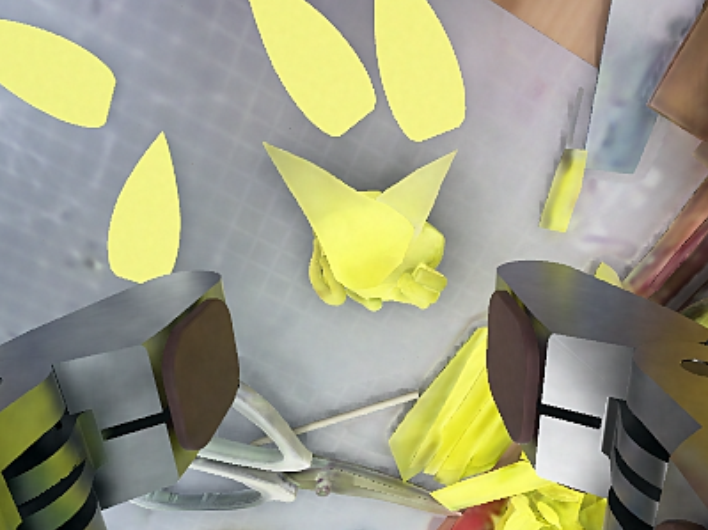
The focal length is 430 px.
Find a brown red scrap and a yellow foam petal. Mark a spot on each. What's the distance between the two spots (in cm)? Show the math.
Brown red scrap: pixel (673, 240), depth ≈ 16.4 cm
Yellow foam petal: pixel (70, 82), depth ≈ 14.7 cm
Gap in the image plane ≈ 22.3 cm
Depth gap = 16.4 - 14.7 = 1.7 cm
Total distance = √(gap in the image plane² + depth gap²) = √(22.3² + 1.7²) = 22.4 cm
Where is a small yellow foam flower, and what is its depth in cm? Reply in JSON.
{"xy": [352, 227], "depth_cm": 13.5}
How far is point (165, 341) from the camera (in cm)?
8.7
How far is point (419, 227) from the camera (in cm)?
14.1
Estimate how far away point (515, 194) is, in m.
0.16
